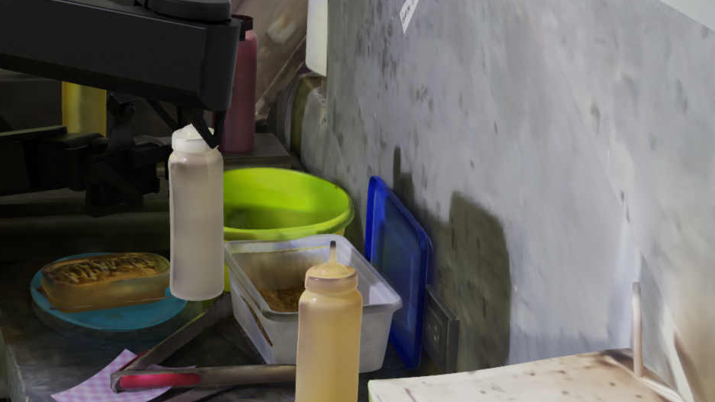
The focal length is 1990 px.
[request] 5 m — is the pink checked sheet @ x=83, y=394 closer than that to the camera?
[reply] Yes
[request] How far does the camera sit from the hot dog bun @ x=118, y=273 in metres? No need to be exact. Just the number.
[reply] 2.6
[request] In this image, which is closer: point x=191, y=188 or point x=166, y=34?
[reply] point x=166, y=34
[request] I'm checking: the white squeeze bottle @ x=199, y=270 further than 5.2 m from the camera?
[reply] No
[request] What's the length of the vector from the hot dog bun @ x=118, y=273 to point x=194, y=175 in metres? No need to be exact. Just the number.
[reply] 0.3
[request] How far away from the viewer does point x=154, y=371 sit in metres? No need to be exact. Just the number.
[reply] 2.4
